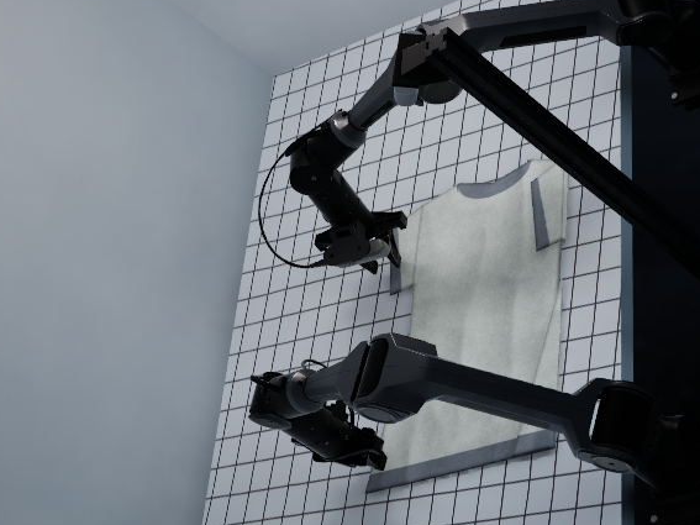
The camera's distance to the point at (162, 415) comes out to 2.82 metres.
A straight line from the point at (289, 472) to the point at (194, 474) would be 0.17 metres long.
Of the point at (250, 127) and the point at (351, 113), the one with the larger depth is the point at (250, 127).
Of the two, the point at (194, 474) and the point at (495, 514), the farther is the point at (194, 474).
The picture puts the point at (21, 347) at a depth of 2.64 metres.
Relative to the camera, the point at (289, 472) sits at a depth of 2.75 metres.
